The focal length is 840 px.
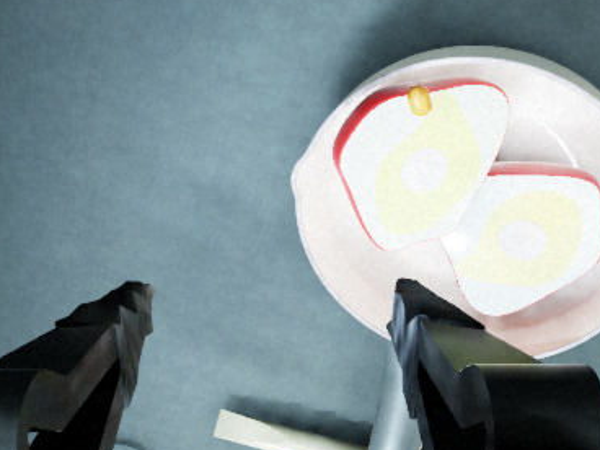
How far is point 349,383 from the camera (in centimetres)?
36.2

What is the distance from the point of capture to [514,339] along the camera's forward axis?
30.8cm

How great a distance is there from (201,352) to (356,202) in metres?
0.143

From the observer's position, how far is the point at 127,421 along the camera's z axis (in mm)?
405

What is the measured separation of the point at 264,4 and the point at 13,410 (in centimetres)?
18.9

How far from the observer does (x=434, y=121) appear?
0.254 metres

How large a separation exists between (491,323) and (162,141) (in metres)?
0.144

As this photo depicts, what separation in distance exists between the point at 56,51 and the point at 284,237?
115 mm

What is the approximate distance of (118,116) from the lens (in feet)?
1.075

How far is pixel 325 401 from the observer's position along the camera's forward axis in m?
0.370

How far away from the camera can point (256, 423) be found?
0.371m

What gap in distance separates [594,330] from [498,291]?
3.4 cm

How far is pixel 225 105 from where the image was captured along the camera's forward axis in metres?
0.314

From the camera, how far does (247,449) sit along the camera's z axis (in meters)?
0.395

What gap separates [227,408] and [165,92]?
0.496 ft

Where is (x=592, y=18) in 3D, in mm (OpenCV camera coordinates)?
(95, -67, 267)

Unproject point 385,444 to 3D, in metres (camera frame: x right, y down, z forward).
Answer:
(0.033, 0.084, 0.329)

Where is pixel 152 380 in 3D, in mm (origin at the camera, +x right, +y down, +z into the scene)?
(-68, 71, 389)
